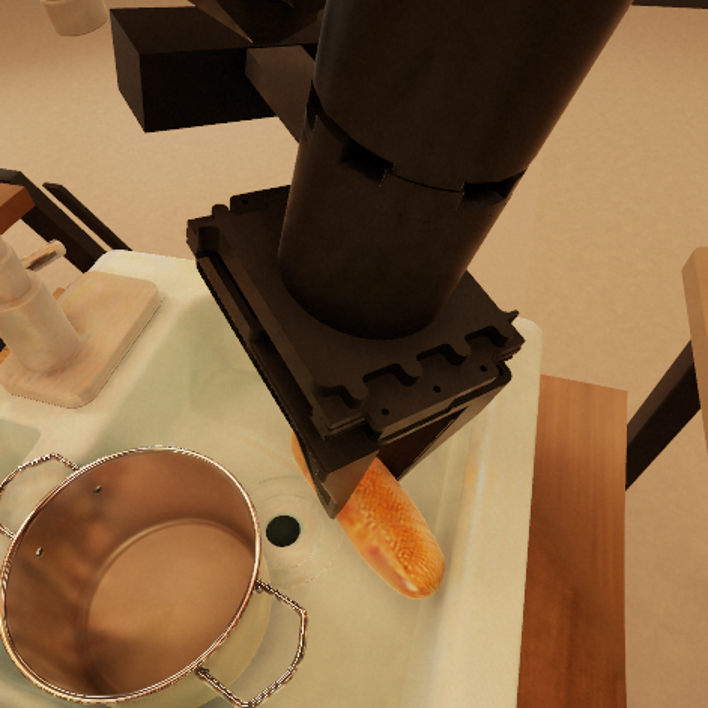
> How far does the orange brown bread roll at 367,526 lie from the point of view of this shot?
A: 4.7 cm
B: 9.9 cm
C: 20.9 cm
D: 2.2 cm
C: 20.9 cm
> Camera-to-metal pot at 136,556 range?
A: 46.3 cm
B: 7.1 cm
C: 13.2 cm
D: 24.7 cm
D: 24.7 cm
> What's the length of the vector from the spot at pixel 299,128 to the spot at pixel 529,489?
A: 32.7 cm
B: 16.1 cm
B: 16.1 cm
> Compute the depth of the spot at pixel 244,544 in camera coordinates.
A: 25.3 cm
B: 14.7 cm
A: 25.3 cm
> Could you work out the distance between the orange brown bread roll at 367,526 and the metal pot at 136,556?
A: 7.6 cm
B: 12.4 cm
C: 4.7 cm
B: 12.4 cm
